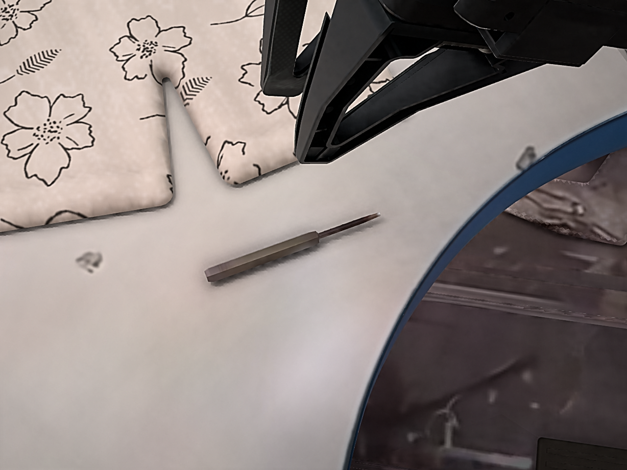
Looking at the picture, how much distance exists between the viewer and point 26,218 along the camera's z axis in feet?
1.06

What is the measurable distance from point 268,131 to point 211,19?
0.232 feet

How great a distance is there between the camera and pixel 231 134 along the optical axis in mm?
339

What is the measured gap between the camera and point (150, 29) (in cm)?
36.5

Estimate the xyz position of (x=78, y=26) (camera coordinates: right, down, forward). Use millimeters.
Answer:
(-114, -101, 370)

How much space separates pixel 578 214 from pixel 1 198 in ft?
3.23

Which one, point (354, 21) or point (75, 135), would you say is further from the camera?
point (75, 135)

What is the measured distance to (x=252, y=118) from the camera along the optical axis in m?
0.34

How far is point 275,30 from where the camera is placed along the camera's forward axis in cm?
22.6

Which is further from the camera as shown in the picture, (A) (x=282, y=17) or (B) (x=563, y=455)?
(B) (x=563, y=455)

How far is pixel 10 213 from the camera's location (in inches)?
12.73

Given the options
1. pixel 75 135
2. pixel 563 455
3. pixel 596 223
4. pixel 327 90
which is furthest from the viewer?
pixel 596 223

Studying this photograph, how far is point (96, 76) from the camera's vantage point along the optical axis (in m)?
0.36

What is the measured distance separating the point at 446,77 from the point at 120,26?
205 mm

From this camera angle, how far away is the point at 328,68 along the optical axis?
0.20 m

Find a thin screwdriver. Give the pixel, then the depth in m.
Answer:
[233, 269], 0.314 m

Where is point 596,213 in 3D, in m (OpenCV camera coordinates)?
(0.427, -0.033, 1.157)
